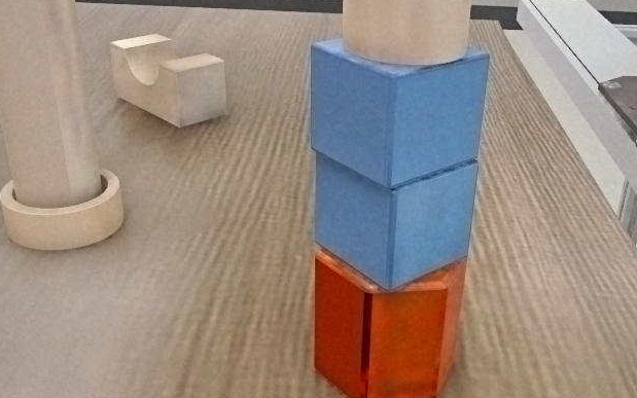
the surface at (357, 173) z distance from camera: 17.9 centimetres
which farther the surface at (568, 215) vs the cream arch @ (145, 64): the cream arch @ (145, 64)
closer one (the red hexagonal block @ (397, 356), the tall cream cylinder @ (54, 161)): the red hexagonal block
sensor-to-surface at (46, 30) distance: 25.4 centimetres
the surface at (128, 103) camera range: 41.5 centimetres
range the cream arch @ (145, 64) to the tall cream cylinder @ (54, 161): 14.7 centimetres
the surface at (257, 15) depth value: 58.5 centimetres
